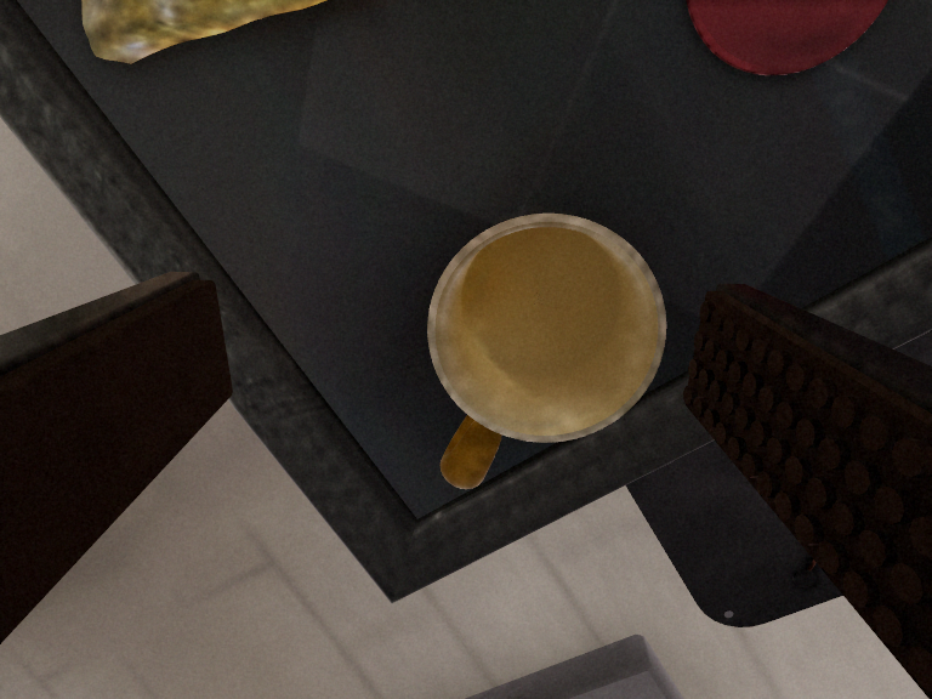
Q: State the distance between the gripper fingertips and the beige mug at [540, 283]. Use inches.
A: About 7.1 inches.
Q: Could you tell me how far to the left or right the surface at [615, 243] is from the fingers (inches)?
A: Right: 2.2 inches.
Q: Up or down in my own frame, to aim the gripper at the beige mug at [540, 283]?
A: Down.
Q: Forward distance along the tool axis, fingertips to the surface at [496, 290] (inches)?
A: About 6.8 inches.
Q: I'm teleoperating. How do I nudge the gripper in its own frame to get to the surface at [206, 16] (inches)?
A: Left: 4.9 inches, up: 3.4 inches and forward: 7.8 inches.
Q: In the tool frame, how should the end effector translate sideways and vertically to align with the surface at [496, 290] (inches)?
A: Right: 0.7 inches and down: 1.7 inches.
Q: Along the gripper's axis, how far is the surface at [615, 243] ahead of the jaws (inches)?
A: About 3.9 inches.
